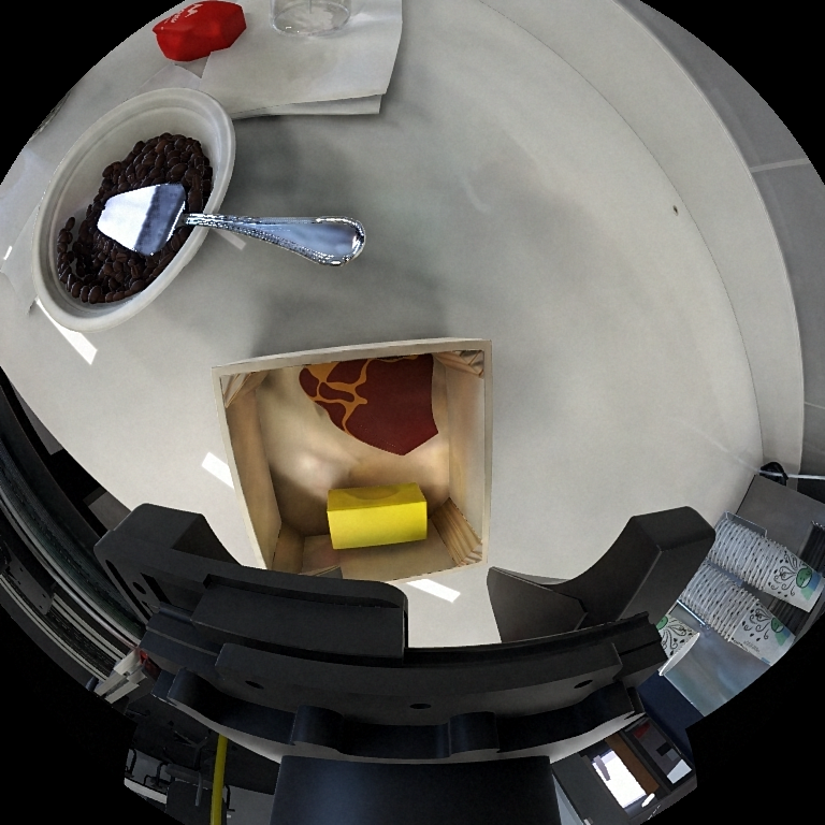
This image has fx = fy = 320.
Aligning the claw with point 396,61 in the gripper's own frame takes 15 millimetres to the left and 336 millimetres up.
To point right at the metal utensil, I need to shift 168 millimetres to the left and 197 millimetres up.
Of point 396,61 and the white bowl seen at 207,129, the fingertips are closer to the white bowl seen at 207,129.
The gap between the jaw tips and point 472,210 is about 230 millimetres.
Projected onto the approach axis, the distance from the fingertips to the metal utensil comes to 44 millimetres.
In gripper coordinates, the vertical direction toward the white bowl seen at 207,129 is up.
